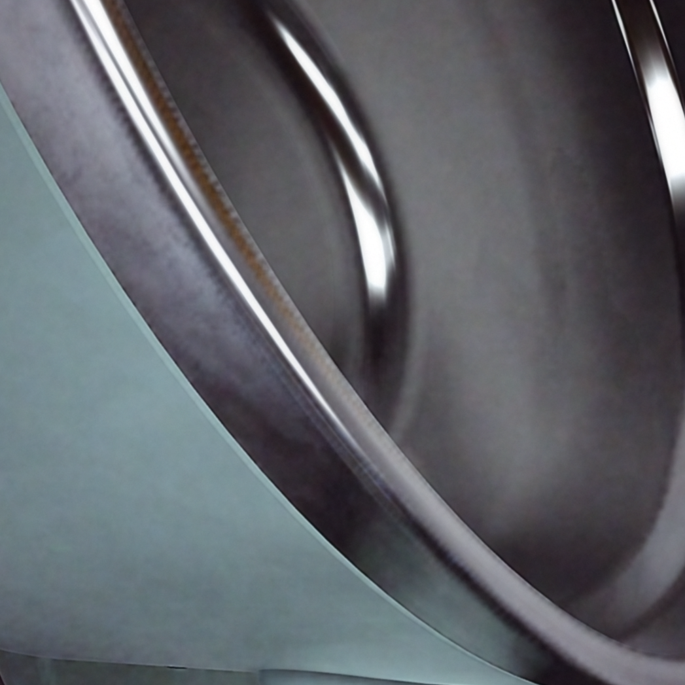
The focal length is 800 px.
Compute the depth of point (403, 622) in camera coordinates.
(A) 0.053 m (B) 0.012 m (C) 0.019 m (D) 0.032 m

(A)

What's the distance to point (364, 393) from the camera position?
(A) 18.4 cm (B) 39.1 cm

(A)

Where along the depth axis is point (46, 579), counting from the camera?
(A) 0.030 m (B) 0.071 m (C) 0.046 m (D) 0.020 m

(B)

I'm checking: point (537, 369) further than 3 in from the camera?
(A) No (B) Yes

(B)

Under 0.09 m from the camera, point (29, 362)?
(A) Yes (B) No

(A)

